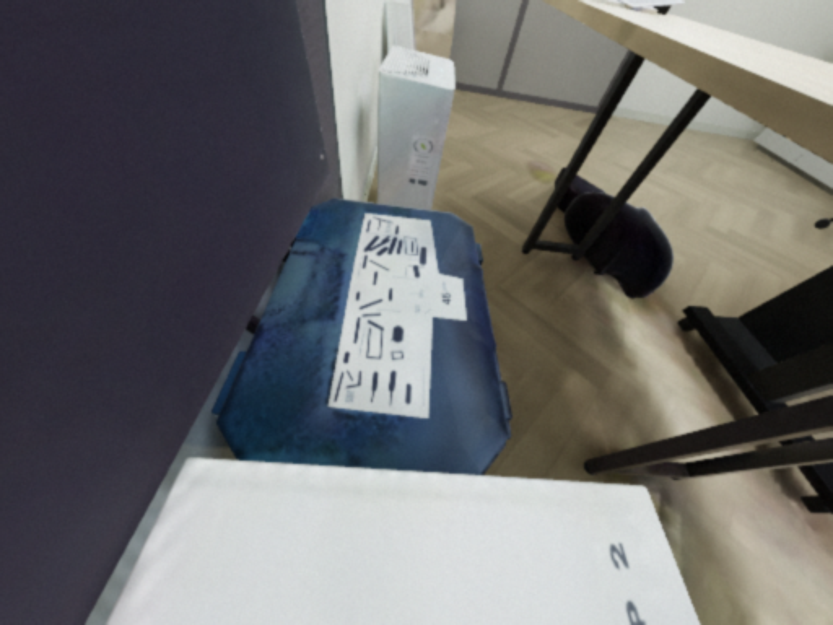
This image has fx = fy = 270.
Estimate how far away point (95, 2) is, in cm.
9.6
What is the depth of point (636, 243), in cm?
101.9
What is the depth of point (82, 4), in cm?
9.3
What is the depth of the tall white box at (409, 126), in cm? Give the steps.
Actual size ~ 21.2 cm
Edge pixels: (377, 123), (445, 131)
Apparent size = sqrt((445 - 377)**2 + (131 - 123)**2) = 68 px
Depth = focal length * actual size / apparent size = 270 * 21.2 / 68 = 84.2 cm
